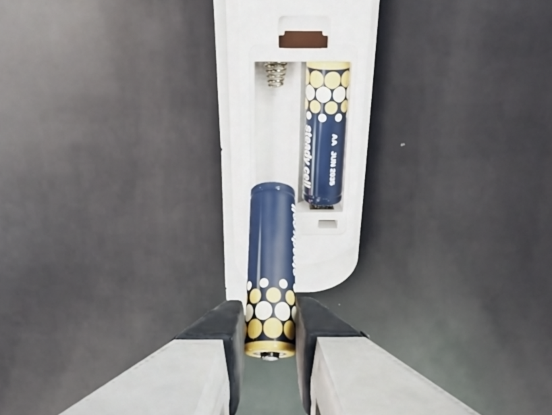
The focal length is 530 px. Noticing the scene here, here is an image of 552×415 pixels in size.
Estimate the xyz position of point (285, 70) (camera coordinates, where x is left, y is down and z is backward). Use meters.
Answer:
(-0.003, -0.046, -0.178)

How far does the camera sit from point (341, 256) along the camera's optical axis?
0.635ft

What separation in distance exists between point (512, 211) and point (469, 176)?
24mm

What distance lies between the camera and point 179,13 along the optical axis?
0.572 ft

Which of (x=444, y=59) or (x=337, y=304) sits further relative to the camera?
(x=337, y=304)

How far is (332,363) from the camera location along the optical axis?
0.106 m

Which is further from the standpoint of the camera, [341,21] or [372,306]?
[372,306]

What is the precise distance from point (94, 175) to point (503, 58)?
15.3cm

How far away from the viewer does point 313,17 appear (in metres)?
0.159

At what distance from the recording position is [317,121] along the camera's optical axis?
172mm

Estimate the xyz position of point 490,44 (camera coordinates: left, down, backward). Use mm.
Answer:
(-74, -56, -180)

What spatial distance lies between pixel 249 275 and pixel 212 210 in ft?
0.194

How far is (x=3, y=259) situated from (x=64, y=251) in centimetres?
2.5

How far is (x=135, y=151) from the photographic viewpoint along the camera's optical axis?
0.635ft

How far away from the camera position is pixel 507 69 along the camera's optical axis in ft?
0.602

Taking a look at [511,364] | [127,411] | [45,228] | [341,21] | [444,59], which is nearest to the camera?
[127,411]

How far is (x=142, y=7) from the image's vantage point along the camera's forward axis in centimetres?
17.3
